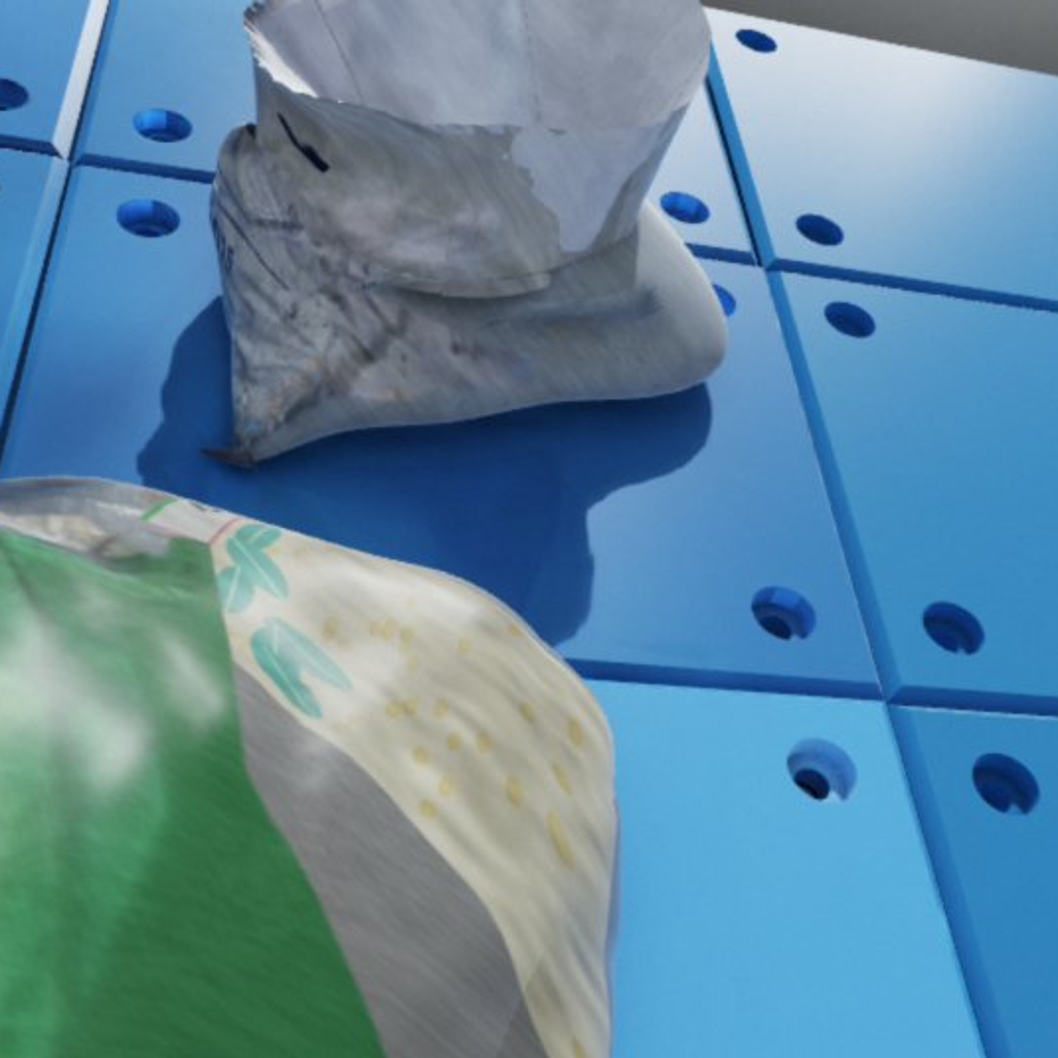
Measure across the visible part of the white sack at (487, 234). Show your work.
True span: about 28.5 cm
Edges: (214, 234), (676, 234)
Span in the image = 676 - 214 = 462 px
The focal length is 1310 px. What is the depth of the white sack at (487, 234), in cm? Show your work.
Depth = focal length * true span / span in the image = 1310 * 28.5 / 462 = 80.8 cm
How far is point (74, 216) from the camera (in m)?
0.84
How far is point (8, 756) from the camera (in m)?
0.37
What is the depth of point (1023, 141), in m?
1.21
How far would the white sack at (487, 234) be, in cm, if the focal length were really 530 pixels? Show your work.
Depth = focal length * true span / span in the image = 530 * 28.5 / 462 = 32.7 cm
